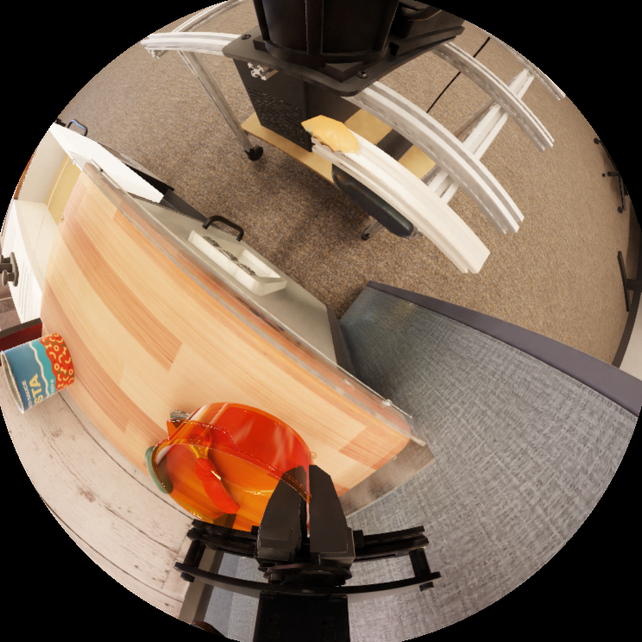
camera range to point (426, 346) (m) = 0.253
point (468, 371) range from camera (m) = 0.175
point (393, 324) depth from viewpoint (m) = 0.361
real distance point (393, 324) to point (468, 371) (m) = 0.191
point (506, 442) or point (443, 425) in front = point (506, 442)
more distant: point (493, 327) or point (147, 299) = point (493, 327)
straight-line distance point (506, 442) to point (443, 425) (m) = 0.063
